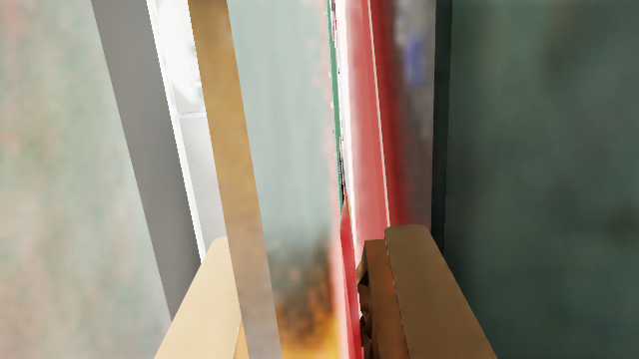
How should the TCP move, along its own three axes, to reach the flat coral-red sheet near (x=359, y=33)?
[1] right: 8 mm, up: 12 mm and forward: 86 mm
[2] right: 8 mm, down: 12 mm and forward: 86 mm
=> 1
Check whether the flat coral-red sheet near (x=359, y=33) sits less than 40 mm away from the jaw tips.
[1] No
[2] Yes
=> 1
